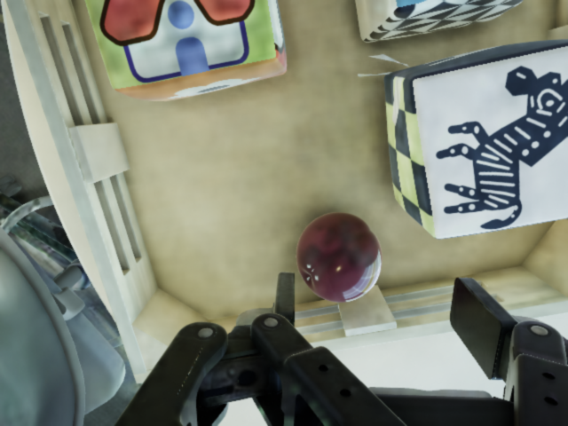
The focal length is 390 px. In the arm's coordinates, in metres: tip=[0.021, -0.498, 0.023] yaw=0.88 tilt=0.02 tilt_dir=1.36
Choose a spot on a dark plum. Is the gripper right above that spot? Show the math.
Dark plum: at (349, 242)
Going straight down, the gripper lands at: (349, 246)
Error right in the picture ≈ 0.000 m
Error up in the picture ≈ 0.003 m
Picture right, in the arm's axes = (cos(yaw), sin(yaw)) = (cos(0.88), sin(0.88)) = (0.637, 0.771)
Picture up, in the arm's axes = (-sin(yaw), cos(yaw)) = (-0.771, 0.637)
Move = error right · picture right + error up · picture up = 0.000 · (0.637, 0.771) + 0.003 · (-0.771, 0.637) = (-0.002, 0.002) m
Goal = tip + move = (0.021, -0.498) + (-0.002, 0.002) = (0.019, -0.496) m
Distance to move = √((-0.002)² + 0.002²) = 0.003 m
Lined up (within 0.02 m)? 0.003 < 0.02, so yes
